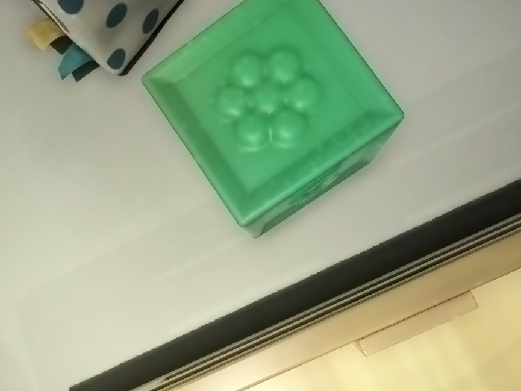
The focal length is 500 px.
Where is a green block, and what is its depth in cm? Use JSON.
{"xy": [249, 84], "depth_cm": 14.3}
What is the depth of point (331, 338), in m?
0.14
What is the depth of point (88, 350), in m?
0.20
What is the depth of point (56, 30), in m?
0.20
